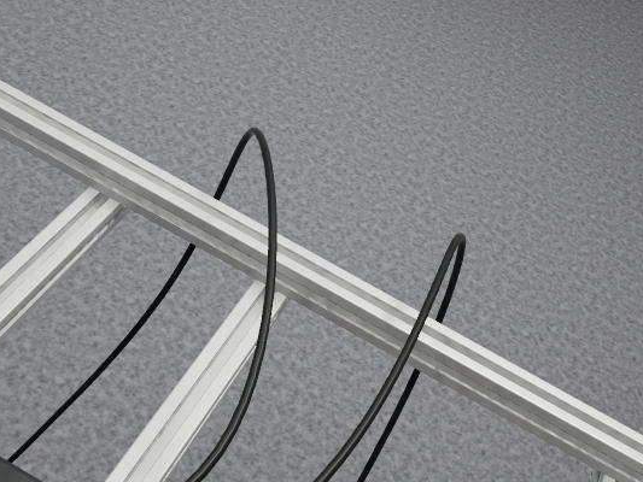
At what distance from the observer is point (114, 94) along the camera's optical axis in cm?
164.0

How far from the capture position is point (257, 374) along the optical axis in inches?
16.83

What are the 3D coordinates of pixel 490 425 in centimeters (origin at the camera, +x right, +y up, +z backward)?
(22.1, -24.2, -140.4)

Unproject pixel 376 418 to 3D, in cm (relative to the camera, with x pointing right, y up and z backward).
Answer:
(7.0, -22.4, -135.0)

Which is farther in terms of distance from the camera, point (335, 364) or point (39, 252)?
point (335, 364)

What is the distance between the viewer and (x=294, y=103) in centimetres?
177.9

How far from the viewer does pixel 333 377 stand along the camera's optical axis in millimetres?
1375

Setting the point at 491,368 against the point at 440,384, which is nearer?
the point at 491,368

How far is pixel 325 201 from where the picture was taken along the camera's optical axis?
162.1 centimetres

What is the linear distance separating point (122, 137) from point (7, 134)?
998mm

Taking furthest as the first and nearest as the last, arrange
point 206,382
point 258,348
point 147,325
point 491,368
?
point 147,325 > point 491,368 > point 206,382 > point 258,348

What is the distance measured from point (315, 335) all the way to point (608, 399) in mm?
436

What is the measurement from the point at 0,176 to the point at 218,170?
32.0 centimetres

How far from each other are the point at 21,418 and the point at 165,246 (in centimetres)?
34.6

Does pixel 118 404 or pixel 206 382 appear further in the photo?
pixel 118 404

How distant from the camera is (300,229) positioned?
155.9 cm

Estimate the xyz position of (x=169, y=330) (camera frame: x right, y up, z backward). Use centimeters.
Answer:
(-19.0, -11.3, -134.2)

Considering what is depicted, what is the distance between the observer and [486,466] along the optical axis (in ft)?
4.44

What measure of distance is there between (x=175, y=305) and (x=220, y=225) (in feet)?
2.70

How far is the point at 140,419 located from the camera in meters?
1.23

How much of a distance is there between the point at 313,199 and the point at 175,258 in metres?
0.27

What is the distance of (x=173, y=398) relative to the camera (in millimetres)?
504

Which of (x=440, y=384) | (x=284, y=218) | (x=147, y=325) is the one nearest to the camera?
(x=147, y=325)
